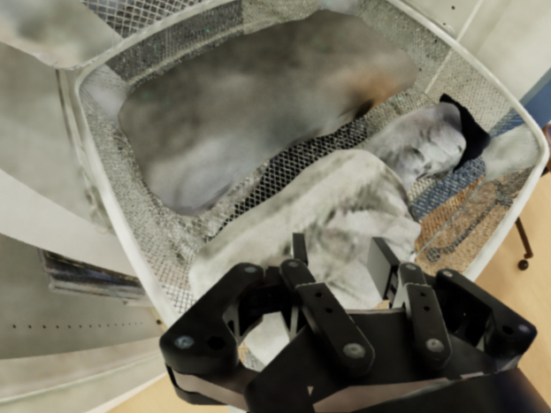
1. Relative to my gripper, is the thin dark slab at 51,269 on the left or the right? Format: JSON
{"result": "left"}
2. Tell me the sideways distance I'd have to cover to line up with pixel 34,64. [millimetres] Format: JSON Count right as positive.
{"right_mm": -276}
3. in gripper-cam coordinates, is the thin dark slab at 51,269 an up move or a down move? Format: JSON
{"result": "down"}
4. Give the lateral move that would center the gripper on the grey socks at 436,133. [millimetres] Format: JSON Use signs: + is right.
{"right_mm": 135}
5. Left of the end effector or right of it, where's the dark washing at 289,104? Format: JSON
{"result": "left"}
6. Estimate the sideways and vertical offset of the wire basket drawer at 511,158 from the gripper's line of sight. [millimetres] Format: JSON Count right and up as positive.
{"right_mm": 269, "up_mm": 58}
